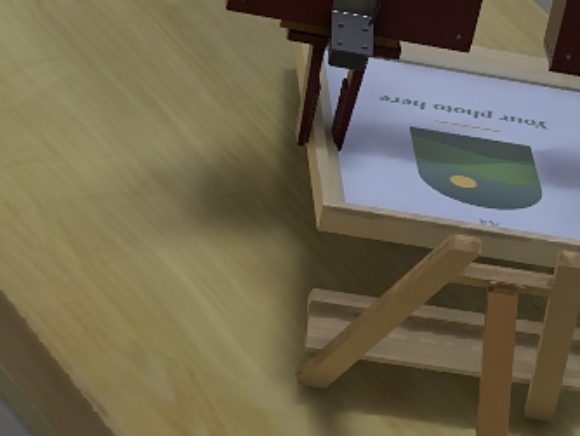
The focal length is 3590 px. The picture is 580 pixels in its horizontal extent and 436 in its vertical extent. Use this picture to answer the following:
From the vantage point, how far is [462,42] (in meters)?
2.320

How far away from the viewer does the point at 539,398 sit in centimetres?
228.8

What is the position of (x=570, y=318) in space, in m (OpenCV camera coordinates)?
(0.169, 0.061, 2.157)

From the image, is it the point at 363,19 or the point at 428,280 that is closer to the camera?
the point at 428,280

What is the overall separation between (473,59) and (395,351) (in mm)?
327

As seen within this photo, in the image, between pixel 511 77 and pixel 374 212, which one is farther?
pixel 511 77

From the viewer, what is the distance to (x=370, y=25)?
90.64 inches

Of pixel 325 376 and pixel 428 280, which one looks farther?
pixel 325 376

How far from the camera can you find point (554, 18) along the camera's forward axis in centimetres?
233.7

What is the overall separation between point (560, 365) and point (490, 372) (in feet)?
0.383

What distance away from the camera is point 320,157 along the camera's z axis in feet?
7.566

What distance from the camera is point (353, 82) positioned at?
234.0cm

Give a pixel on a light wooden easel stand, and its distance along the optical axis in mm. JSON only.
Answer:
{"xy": [487, 336], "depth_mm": 2118}

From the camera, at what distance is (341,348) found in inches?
88.01

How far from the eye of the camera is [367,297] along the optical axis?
7.472ft

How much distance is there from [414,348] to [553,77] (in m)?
0.333

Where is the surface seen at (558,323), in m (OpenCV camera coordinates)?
(0.162, 0.064, 2.166)

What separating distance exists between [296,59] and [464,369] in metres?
0.315
